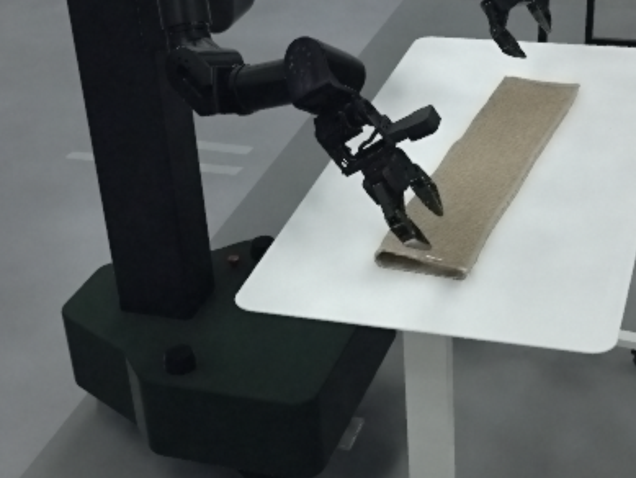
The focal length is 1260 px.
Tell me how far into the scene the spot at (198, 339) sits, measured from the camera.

9.0 feet

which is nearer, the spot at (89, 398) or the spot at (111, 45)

the spot at (111, 45)

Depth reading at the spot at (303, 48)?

6.2 feet

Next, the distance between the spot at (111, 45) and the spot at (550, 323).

3.6 feet

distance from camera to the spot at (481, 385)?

10.1 feet

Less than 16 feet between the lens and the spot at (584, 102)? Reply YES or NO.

YES

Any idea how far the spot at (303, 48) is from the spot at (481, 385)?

4.6 feet

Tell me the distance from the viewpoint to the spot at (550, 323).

6.2 feet

